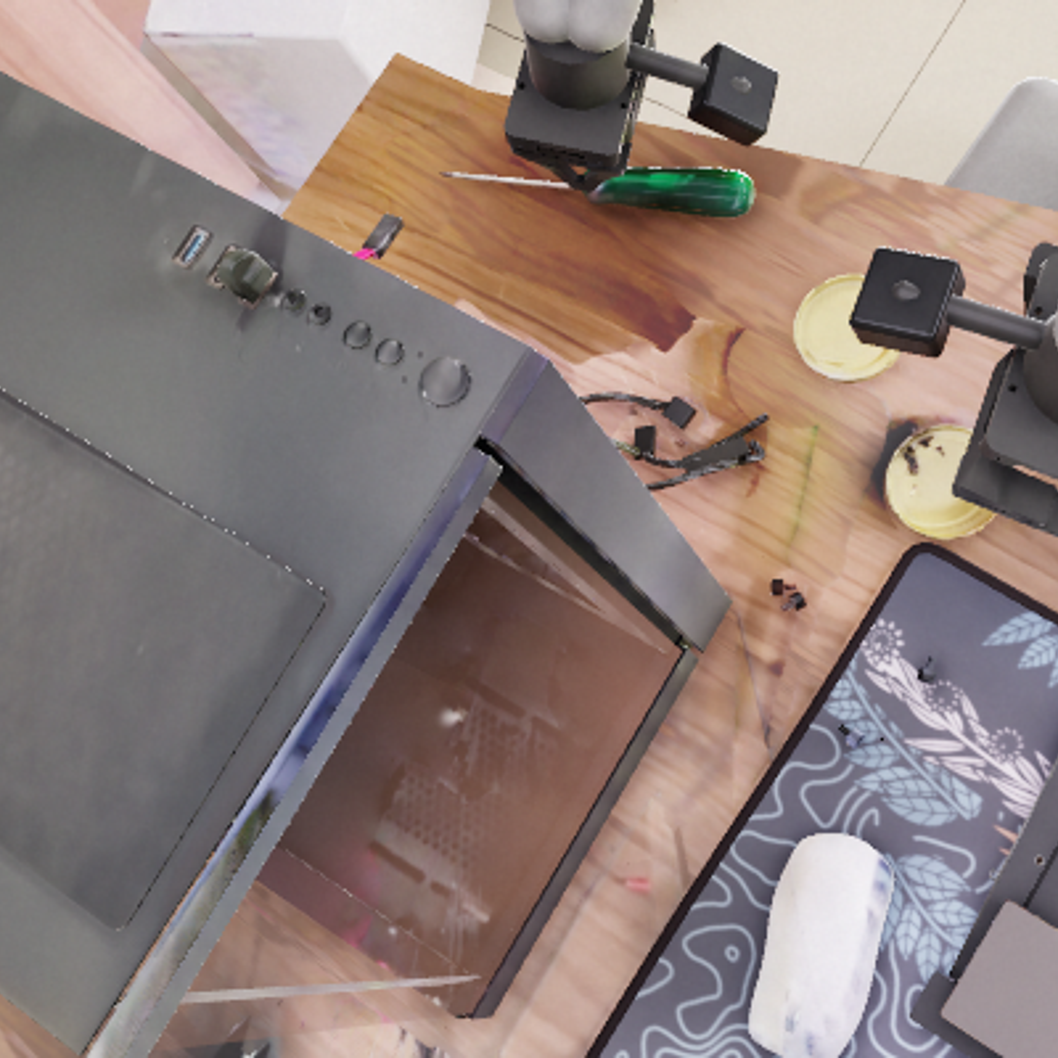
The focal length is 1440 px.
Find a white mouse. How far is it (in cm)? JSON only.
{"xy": [810, 972], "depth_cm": 74.8}
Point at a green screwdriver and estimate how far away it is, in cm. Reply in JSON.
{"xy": [715, 197], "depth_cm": 90.5}
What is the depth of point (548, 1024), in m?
0.81
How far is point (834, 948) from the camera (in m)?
0.75
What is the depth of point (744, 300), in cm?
90.7
